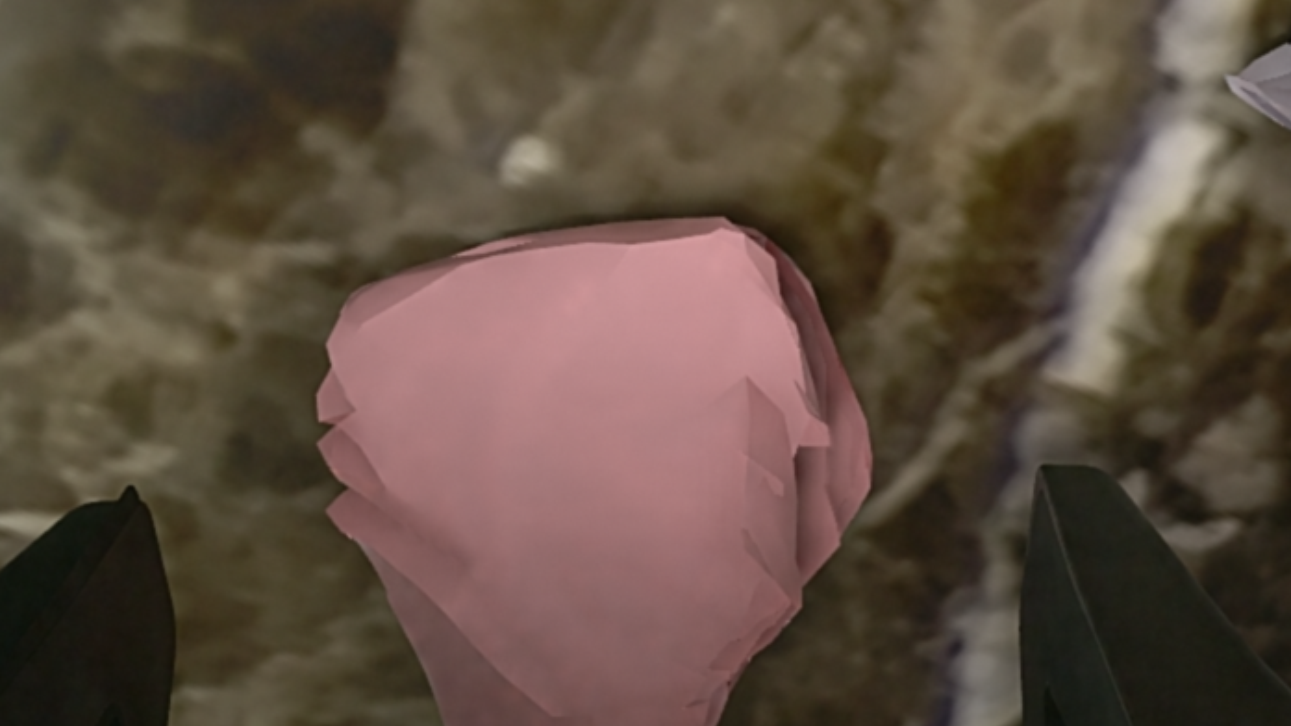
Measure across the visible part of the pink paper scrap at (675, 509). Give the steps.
Real span ~ 3.8 cm
Endpoints: (400, 622), (868, 432)
Span in pixels = sqrt((868 - 400)**2 + (622 - 432)**2) = 505 px
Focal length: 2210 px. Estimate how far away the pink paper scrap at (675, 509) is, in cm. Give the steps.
Distance = focal length * real span / span in pixels = 2210 * 3.8 / 505 = 16.6 cm
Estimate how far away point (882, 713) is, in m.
0.186
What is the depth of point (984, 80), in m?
0.151
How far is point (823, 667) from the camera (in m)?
0.183
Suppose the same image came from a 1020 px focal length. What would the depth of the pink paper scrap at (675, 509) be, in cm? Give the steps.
Distance = focal length * real span / span in pixels = 1020 * 3.8 / 505 = 7.7 cm
